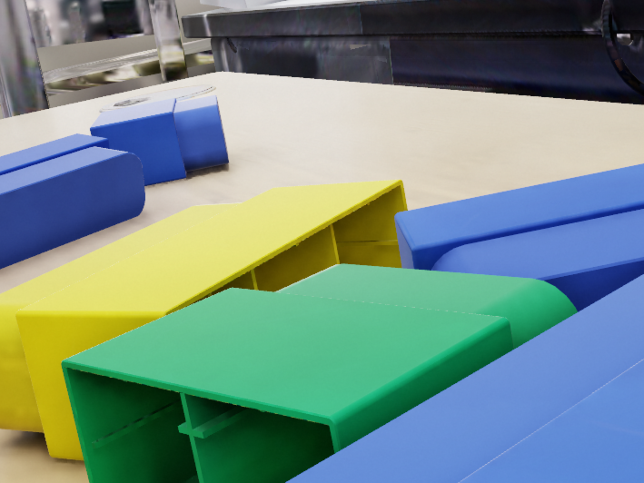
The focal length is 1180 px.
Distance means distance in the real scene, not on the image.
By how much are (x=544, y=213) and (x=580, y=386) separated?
8.3 centimetres

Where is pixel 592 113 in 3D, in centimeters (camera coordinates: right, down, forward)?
(11.6, -5.5, 50.7)

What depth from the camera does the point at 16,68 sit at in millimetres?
1034

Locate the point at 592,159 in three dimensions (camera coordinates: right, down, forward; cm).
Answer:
(9.5, -2.9, 41.6)

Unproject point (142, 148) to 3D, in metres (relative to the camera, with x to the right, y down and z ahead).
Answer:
(-0.081, -0.042, 0.527)

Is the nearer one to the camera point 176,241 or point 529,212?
point 529,212

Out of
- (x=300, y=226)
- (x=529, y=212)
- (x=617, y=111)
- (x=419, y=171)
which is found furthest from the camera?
(x=617, y=111)

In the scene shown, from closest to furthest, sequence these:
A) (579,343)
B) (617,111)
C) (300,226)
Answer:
(579,343), (300,226), (617,111)

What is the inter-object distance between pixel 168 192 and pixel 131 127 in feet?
0.129

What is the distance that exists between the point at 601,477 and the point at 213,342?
8.0 centimetres

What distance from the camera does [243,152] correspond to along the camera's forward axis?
581mm

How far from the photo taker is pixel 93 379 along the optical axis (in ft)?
0.638

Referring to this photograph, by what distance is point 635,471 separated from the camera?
119 mm

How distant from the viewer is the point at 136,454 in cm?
20.2

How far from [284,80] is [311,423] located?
720 mm

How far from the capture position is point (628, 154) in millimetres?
413

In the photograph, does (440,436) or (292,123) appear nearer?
(440,436)

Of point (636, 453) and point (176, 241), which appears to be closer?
point (636, 453)

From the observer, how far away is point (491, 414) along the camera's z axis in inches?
5.63

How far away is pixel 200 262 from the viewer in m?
0.238

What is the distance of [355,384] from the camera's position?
0.157 meters

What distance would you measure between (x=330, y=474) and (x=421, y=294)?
0.212 ft
